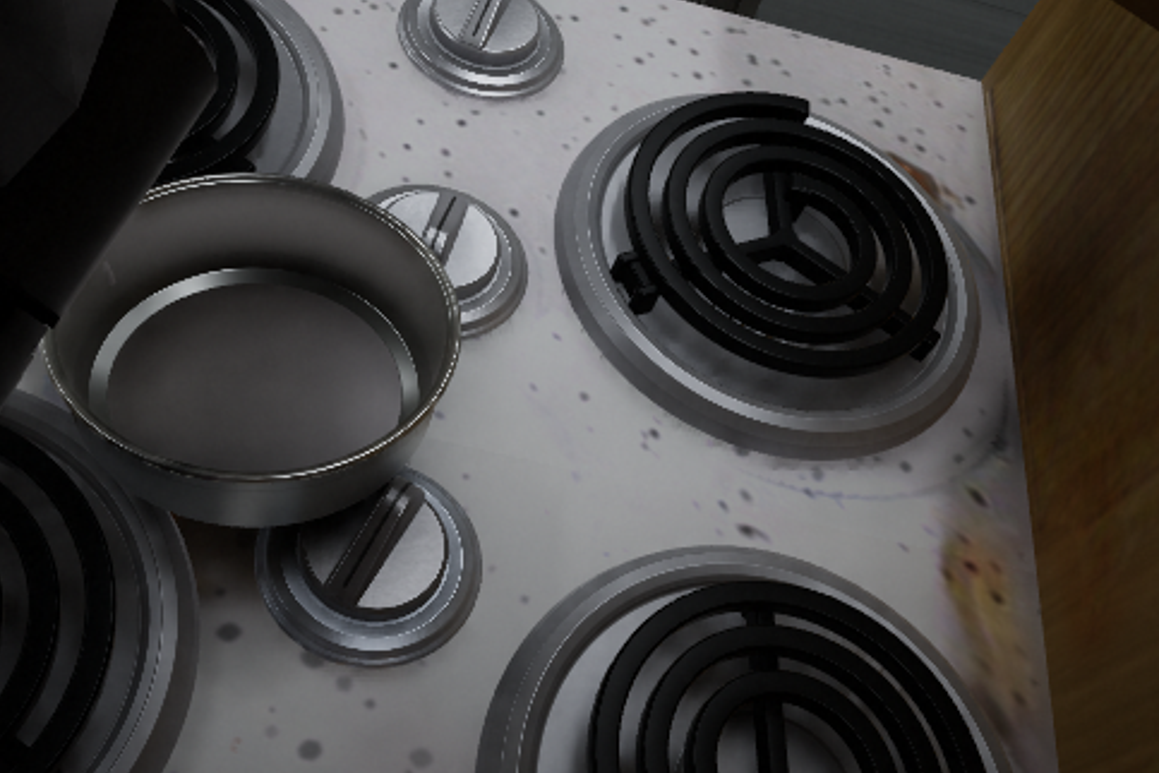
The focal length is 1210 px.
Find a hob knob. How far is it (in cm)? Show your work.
Location: (356, 553)
Endpoints: (309, 590), (443, 525)
Apparent size = sqrt((443 - 309)^2 + (590 - 525)^2) = 149 px
Actual size: about 3.7 cm
Distance = focal length * actual size / apparent size = 1210 * 3.7 / 149 = 30.0 cm
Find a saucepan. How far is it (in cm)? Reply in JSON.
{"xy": [269, 332], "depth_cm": 32.3}
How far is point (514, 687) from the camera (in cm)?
28.8
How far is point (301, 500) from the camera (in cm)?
27.6
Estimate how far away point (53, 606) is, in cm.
26.2
